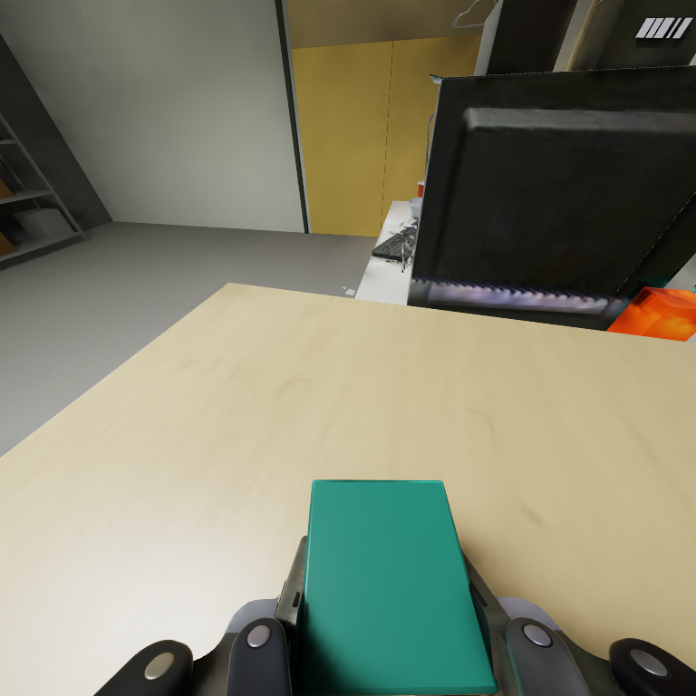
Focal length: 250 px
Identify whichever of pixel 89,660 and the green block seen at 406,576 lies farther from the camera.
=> Pixel 89,660.
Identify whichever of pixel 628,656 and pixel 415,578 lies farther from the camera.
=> Pixel 415,578.
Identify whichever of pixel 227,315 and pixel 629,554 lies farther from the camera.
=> Pixel 227,315.
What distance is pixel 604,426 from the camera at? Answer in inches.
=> 8.7 in.
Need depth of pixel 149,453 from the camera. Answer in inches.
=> 8.1 in.
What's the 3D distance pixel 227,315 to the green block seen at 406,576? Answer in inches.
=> 14.0 in.
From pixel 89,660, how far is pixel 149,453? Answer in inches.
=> 4.4 in.
